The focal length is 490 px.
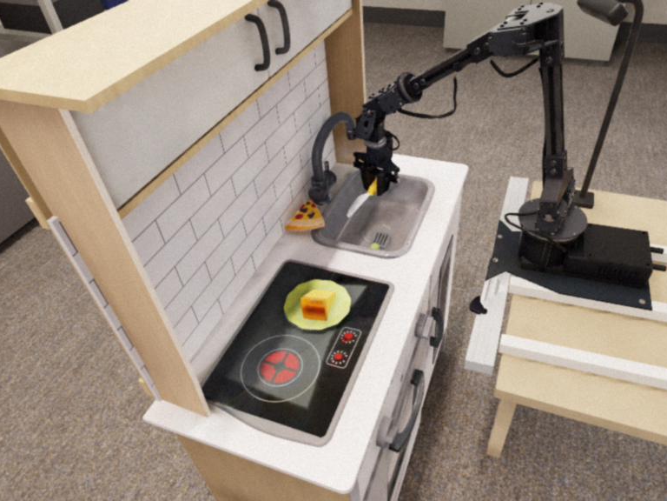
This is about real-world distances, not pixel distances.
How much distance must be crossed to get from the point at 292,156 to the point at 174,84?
39.3 cm

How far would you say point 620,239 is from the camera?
2.439 ft

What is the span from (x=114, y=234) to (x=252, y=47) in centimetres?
27.8

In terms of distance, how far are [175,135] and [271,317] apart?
33.2 centimetres

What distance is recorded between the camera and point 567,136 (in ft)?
6.879

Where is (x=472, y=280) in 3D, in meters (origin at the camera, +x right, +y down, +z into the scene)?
(0.438, 0.094, 1.514)

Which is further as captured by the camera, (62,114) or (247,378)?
(247,378)

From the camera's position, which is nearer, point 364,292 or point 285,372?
point 285,372

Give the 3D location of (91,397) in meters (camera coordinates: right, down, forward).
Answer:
(-0.635, 0.387, 1.324)

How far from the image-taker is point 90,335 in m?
1.486

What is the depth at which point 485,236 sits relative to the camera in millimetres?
1662

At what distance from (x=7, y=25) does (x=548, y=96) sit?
2170mm

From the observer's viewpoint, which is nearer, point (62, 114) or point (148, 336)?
point (62, 114)

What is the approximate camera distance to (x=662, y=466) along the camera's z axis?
105.2 cm

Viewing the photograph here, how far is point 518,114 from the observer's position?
2271 mm

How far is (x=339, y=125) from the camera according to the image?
0.974 m

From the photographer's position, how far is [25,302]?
5.291ft

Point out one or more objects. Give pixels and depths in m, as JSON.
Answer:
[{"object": "knob", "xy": [386, 422], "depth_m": 0.627}, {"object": "toy pizza slice", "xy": [310, 211], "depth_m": 0.896}, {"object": "cheese wedge", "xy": [320, 306], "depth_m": 0.698}]
